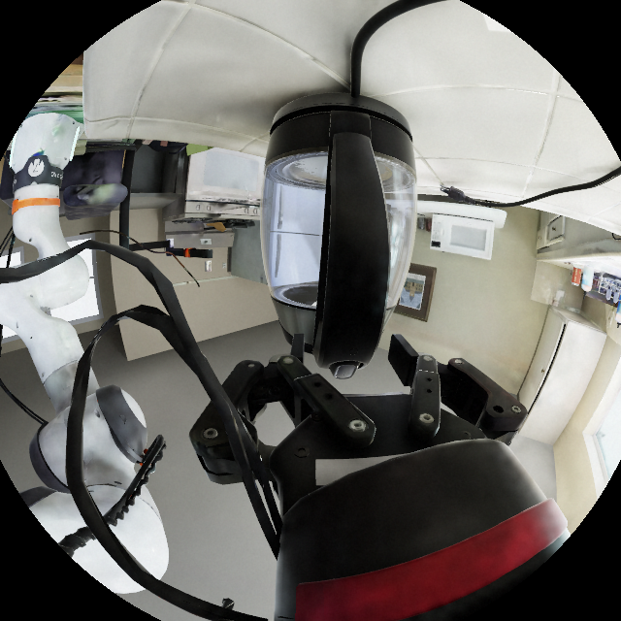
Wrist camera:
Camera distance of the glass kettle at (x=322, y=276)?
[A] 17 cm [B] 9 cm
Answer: [A] 17 cm
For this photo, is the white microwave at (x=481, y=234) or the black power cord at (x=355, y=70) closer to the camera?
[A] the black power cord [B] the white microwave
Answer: [A] the black power cord
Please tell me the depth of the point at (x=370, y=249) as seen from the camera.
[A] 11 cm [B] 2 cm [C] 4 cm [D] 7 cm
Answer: [A] 11 cm
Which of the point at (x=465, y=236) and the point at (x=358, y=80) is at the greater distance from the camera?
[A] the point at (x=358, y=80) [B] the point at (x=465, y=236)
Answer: [B] the point at (x=465, y=236)
